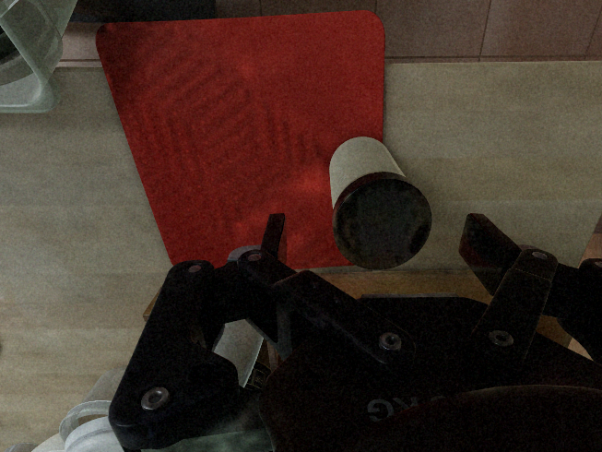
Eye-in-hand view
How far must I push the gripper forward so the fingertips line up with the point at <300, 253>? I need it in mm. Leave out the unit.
100

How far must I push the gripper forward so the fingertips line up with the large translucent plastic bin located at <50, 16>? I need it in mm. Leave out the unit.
103

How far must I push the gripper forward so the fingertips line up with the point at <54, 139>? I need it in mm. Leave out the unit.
107

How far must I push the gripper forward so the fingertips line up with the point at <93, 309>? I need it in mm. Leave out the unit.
106

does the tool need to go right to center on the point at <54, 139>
No

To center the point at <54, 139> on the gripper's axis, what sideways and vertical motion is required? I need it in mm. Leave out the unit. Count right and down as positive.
(-218, -19)

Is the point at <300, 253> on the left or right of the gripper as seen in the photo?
left

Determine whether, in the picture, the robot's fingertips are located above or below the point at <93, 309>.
Above

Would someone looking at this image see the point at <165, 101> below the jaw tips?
No

